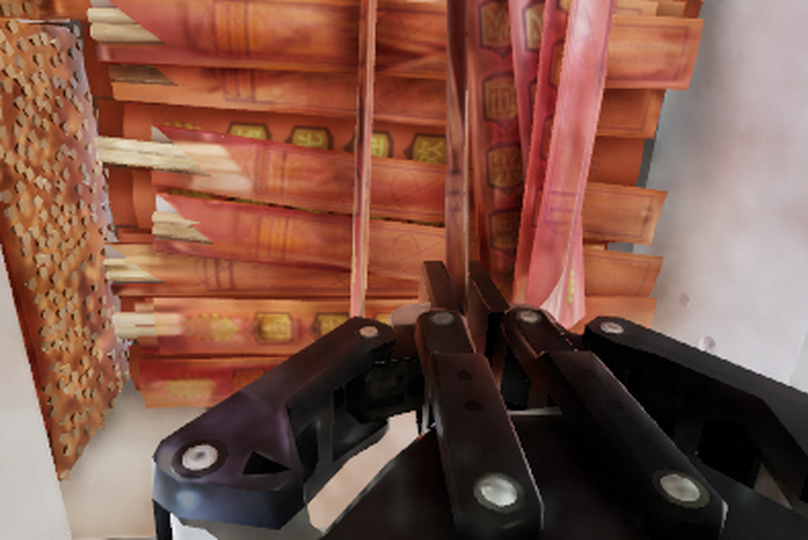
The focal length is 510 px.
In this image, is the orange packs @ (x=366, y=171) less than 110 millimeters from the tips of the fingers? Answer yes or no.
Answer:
yes
